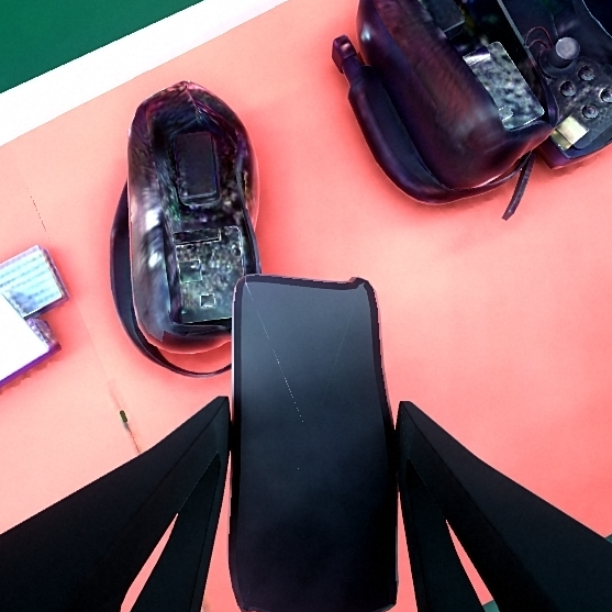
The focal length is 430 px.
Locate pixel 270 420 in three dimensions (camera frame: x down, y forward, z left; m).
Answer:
(0.029, 0.106, 0.009)

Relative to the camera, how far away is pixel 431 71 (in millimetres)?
176

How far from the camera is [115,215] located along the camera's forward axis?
0.194 metres

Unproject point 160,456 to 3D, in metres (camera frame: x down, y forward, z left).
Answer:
(0.027, 0.074, 0.026)

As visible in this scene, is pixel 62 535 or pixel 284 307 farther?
pixel 284 307

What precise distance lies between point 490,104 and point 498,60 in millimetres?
35

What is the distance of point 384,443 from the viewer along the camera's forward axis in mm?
105

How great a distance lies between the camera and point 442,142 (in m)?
0.180

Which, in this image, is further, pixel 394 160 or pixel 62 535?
pixel 394 160

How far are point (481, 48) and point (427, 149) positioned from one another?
1.79 inches

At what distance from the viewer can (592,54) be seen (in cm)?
20.3

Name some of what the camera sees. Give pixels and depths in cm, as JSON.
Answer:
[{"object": "white flat block", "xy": [1, 343], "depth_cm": 19.0}, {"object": "black housing", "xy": [477, 84], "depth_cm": 17.0}, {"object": "dark grey cover", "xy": [288, 453], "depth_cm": 10.5}]

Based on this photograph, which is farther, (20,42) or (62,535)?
(20,42)

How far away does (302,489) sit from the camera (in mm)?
104

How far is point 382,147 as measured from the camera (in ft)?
0.649

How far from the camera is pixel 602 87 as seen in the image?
20.3 centimetres

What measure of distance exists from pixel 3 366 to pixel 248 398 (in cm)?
14.6

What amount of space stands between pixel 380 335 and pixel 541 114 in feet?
0.442
